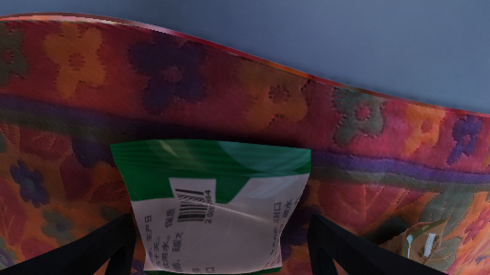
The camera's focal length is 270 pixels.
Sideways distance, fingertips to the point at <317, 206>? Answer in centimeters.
Right 4.5 centimeters
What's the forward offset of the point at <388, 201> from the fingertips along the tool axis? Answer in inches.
About 0.4 inches
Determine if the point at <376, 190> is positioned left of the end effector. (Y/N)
N
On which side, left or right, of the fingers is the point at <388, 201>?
Right
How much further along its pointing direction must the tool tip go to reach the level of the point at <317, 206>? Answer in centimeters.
About 1.0 centimeters
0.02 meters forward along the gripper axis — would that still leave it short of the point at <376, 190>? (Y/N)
N
